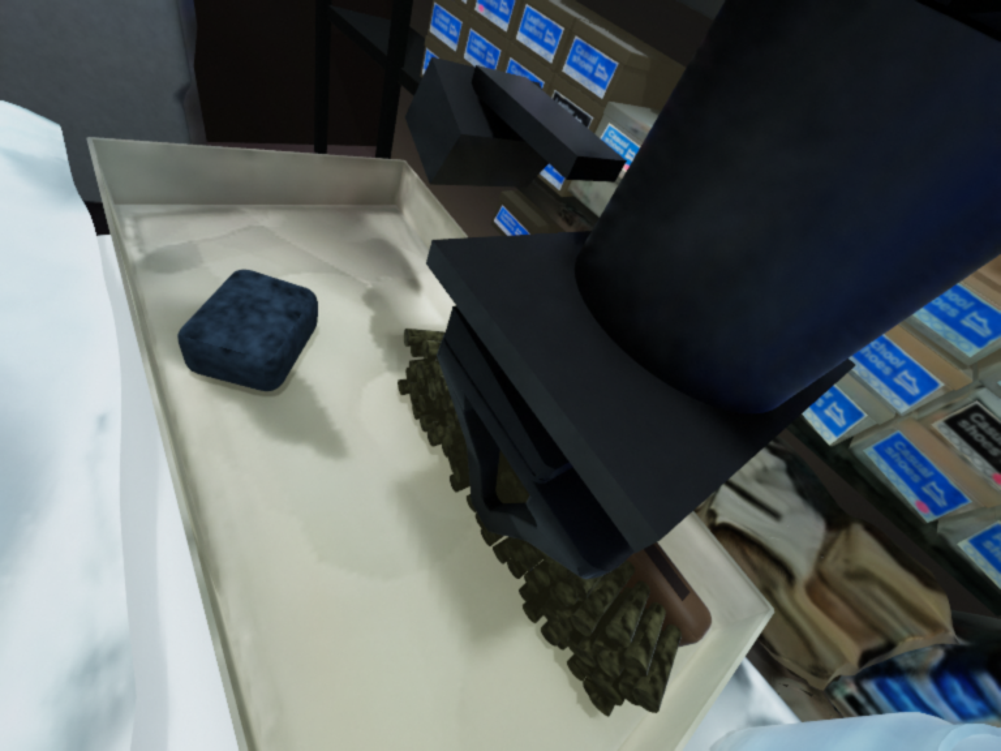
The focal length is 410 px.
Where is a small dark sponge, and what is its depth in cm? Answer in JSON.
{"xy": [265, 327], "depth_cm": 16.4}
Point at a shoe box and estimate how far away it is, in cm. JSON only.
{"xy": [544, 41], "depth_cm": 92.1}
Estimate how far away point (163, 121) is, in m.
0.376
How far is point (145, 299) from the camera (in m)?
0.183
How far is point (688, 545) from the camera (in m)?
0.175
